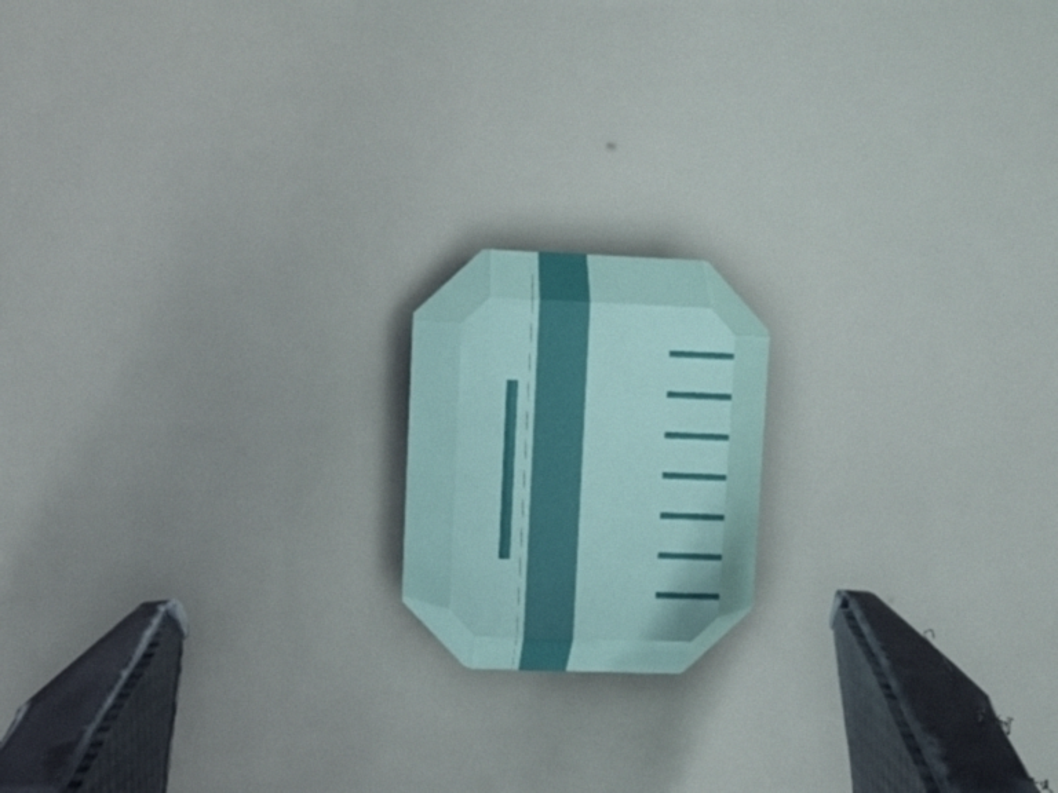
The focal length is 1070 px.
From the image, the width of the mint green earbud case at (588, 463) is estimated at 4.5cm.
